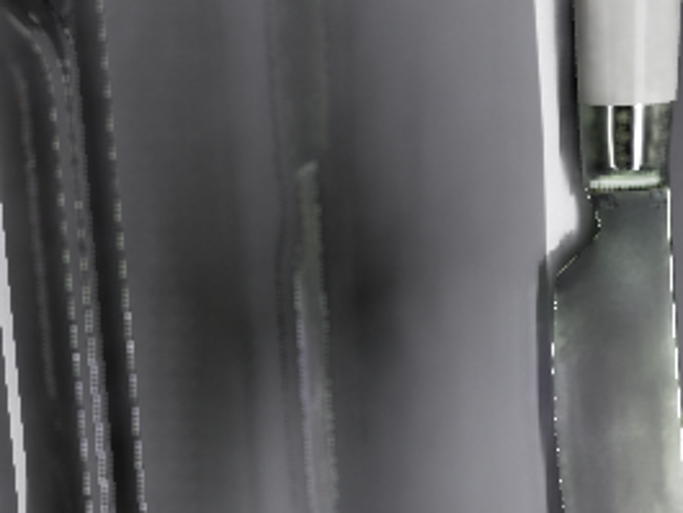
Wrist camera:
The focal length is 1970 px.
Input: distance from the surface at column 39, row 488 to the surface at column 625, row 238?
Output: 112 mm.
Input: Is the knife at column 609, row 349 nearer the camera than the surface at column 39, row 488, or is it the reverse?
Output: The surface at column 39, row 488.
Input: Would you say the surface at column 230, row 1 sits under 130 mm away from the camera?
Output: No.
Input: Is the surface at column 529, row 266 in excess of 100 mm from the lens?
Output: Yes.
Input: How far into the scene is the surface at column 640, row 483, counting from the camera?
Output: 251 mm.
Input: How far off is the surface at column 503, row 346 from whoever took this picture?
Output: 251 mm.
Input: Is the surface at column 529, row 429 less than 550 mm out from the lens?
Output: Yes.
